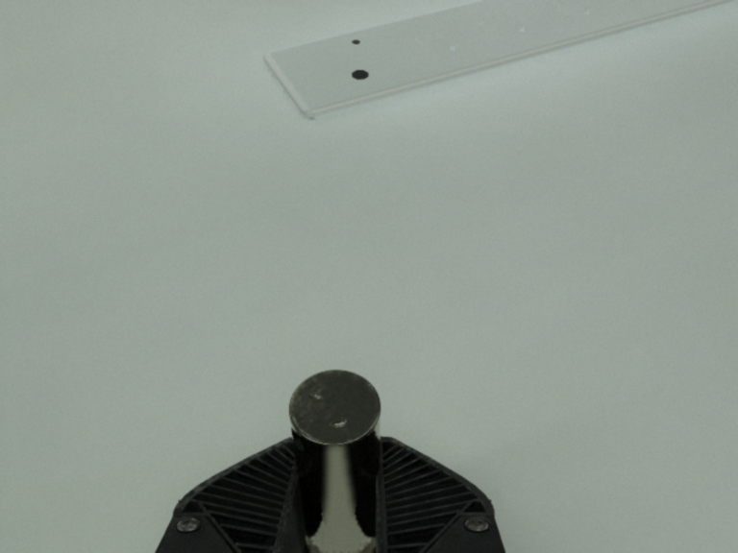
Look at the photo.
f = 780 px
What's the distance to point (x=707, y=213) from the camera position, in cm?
Somewhere near 31.5 centimetres.

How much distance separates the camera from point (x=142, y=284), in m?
Estimated at 0.287 metres.

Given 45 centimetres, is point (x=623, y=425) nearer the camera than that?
Yep

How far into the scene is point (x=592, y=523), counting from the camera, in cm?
About 22.4 centimetres.

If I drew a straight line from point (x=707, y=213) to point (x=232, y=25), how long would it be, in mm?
I'd say 259 millimetres.

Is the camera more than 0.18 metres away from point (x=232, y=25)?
Yep

